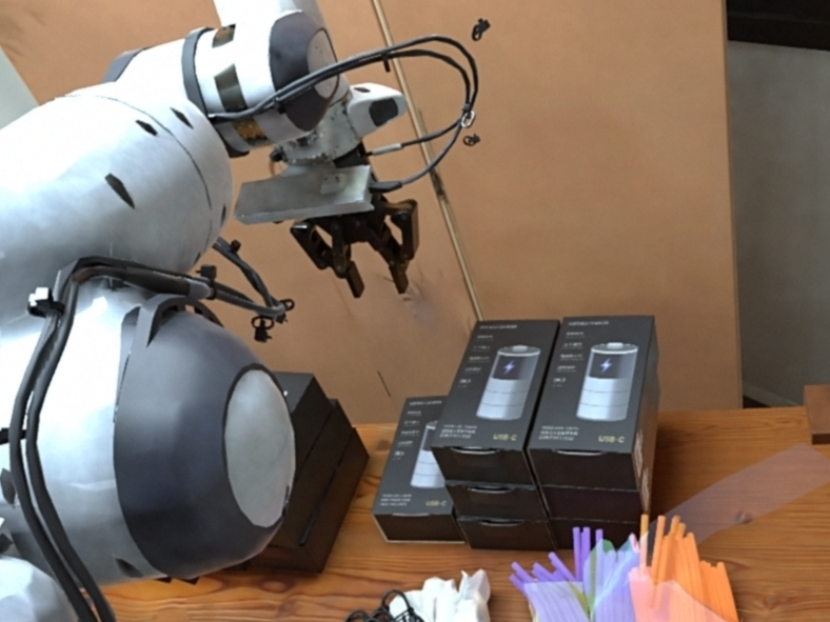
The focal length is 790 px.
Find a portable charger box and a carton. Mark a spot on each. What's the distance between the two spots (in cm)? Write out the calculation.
Portable charger box: at (624, 353), depth ≈ 82.3 cm
Carton: at (491, 459), depth ≈ 79.1 cm
Difference across the image ≈ 17.5 cm
Depth difference = 82.3 − 79.1 = 3.2 cm
Straight-line distance = √(difference across the image² + depth difference²) = √(17.5² + 3.2²) = 17.8 cm
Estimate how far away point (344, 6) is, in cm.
103.0
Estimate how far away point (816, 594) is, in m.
0.776
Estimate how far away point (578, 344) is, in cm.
85.0
